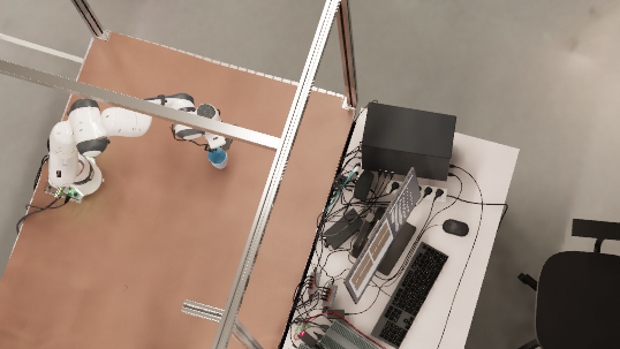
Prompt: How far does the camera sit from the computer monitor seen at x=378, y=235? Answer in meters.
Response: Approximately 4.37 m.

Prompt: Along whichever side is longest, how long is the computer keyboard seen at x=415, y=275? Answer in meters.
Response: Somewhere around 0.44 m.

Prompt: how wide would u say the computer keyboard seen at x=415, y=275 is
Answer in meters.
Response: About 0.13 m across.

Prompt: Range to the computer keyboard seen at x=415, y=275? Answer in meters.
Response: The computer keyboard seen at x=415, y=275 sits about 4.68 m away.

